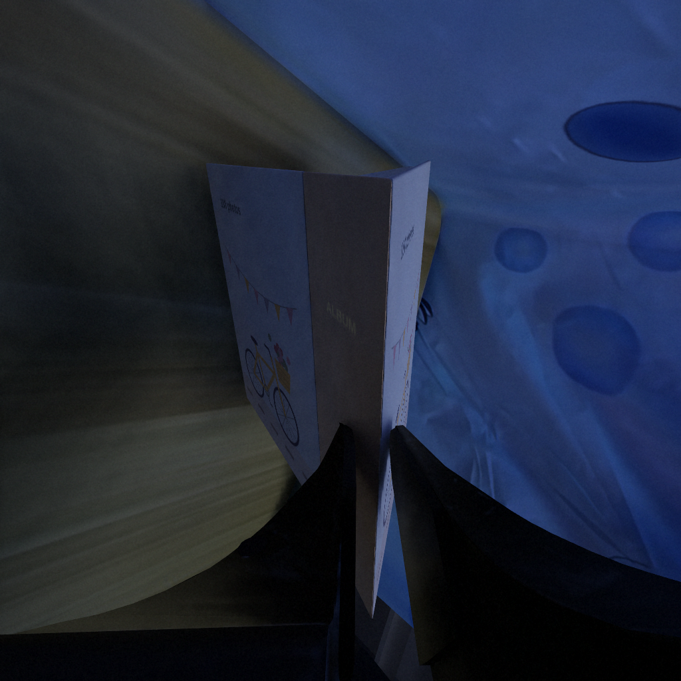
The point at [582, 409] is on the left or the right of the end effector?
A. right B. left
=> A.
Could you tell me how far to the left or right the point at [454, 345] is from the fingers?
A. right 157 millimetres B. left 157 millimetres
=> A.
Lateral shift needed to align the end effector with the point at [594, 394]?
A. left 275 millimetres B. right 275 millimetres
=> B.
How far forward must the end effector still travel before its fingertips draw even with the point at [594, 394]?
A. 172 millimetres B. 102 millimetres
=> A.
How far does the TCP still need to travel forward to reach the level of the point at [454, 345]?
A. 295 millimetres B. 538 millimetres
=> A.
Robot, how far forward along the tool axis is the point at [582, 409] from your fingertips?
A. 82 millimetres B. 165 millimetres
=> B.
